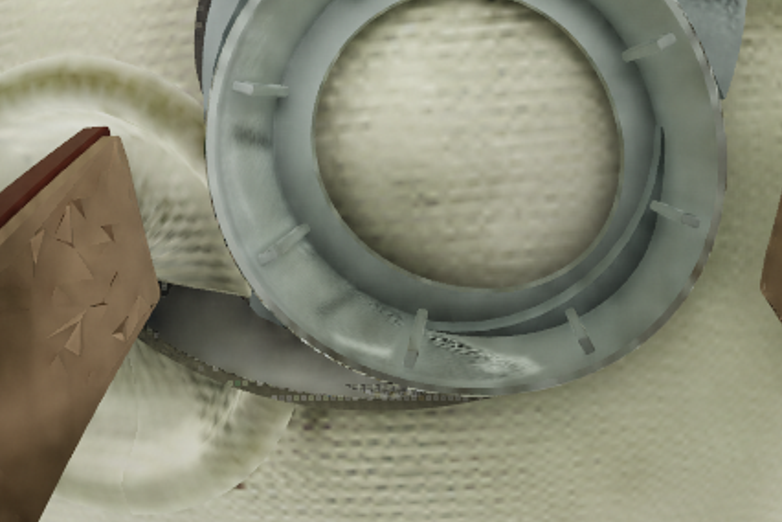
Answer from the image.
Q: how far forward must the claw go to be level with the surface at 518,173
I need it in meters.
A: I'd say 0.027 meters.
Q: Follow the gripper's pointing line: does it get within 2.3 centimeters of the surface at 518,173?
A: yes
